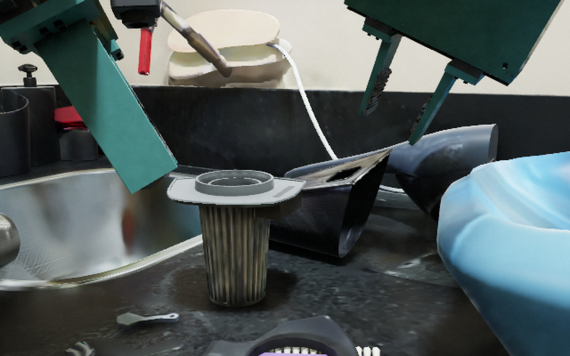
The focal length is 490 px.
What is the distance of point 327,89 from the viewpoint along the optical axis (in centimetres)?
78.2

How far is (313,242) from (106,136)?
28.7 centimetres

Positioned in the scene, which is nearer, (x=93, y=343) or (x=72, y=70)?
(x=72, y=70)

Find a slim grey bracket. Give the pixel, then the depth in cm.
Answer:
(123, 323), 35.0 cm

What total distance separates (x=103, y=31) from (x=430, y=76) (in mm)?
532

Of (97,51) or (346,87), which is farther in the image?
(346,87)

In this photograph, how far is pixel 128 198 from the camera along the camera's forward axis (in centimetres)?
90.3

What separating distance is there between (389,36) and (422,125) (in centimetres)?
8.2

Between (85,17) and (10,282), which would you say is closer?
(85,17)

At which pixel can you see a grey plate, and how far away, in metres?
(305, 335), 0.291 metres

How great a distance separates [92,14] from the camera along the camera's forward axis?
21.3 centimetres

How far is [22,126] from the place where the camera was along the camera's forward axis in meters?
0.846

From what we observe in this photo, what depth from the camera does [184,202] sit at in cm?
34.2

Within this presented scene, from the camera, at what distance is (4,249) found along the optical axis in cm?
42.3

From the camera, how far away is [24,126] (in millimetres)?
851

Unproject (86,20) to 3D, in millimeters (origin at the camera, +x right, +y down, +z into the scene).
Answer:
(-87, -70, 216)

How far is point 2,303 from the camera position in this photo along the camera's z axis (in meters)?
0.388

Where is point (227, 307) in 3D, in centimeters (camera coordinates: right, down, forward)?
(-4.5, 10.1, 38.2)

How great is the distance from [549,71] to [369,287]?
16.04 inches
